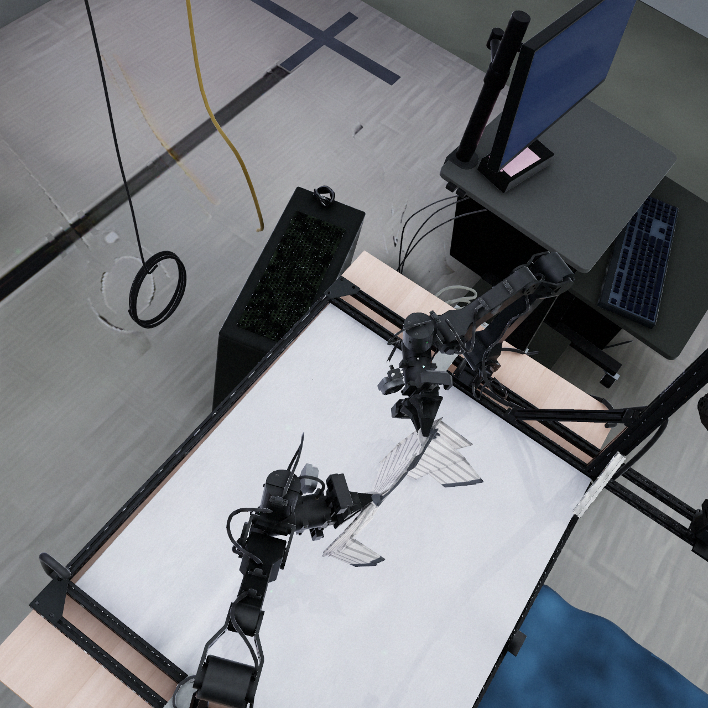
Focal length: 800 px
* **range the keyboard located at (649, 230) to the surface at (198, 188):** 168 cm
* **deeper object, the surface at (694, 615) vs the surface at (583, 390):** the surface at (583, 390)
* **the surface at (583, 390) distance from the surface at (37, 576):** 189 cm
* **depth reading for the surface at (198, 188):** 306 cm
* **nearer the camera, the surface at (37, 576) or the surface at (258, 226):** the surface at (37, 576)
